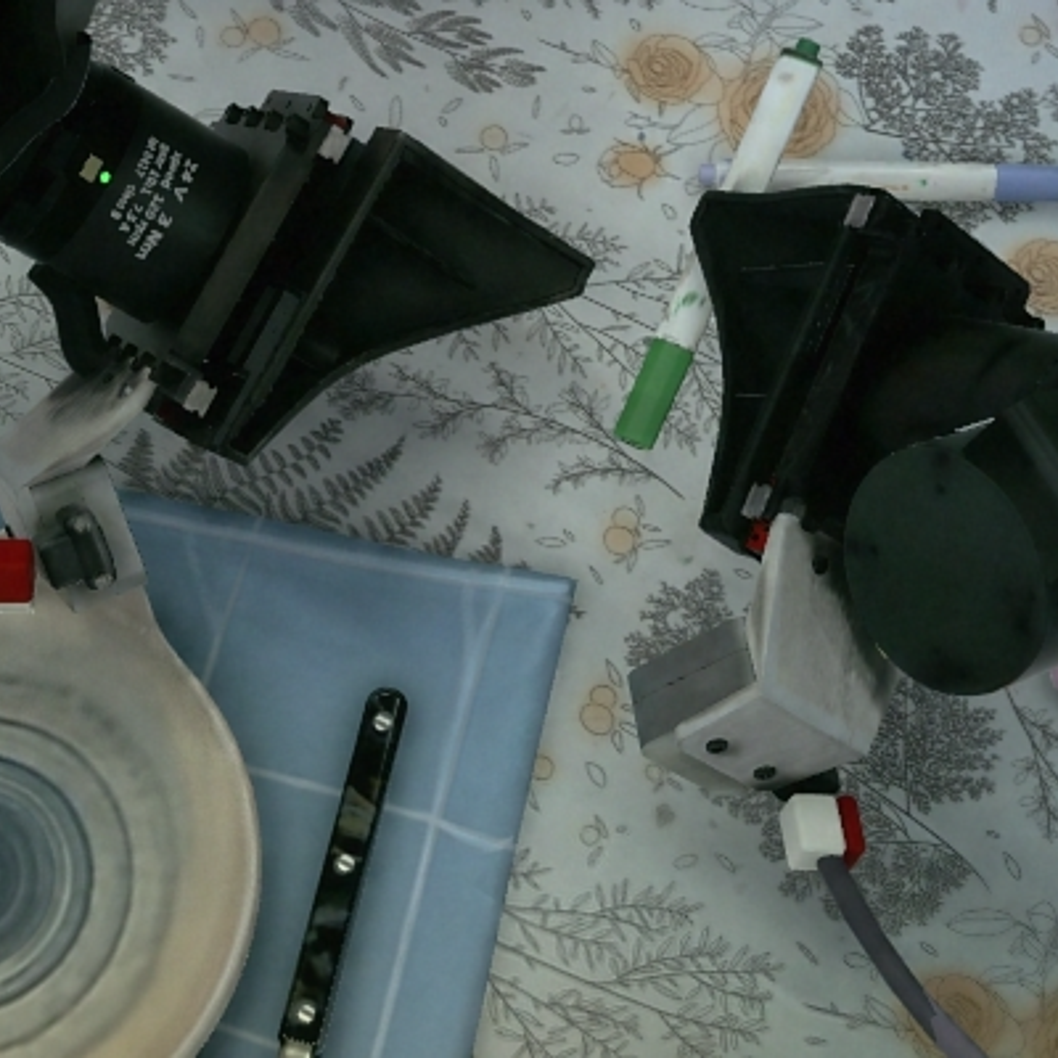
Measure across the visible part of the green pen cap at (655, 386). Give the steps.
Real size ~ 3.2 cm
Edges: (629, 446), (675, 344)
Size in the image = sqrt((675 - 629)**2 + (446 - 344)**2) = 112 px
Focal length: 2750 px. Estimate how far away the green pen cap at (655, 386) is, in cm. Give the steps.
Distance = focal length * real size / size in the image = 2750 * 3.2 / 112 = 78.6 cm
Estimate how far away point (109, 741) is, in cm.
85.8
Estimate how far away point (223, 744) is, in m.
0.839
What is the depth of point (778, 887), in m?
0.848
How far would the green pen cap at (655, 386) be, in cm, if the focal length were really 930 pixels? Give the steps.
Distance = focal length * real size / size in the image = 930 * 3.2 / 112 = 26.6 cm
